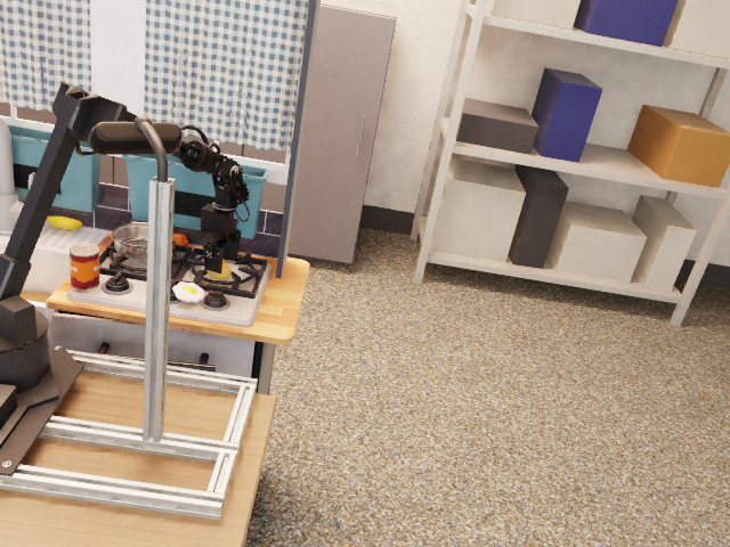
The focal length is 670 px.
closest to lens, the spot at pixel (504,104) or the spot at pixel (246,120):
spot at pixel (246,120)
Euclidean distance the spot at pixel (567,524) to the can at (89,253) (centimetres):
118.6
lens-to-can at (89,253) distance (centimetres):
104.9
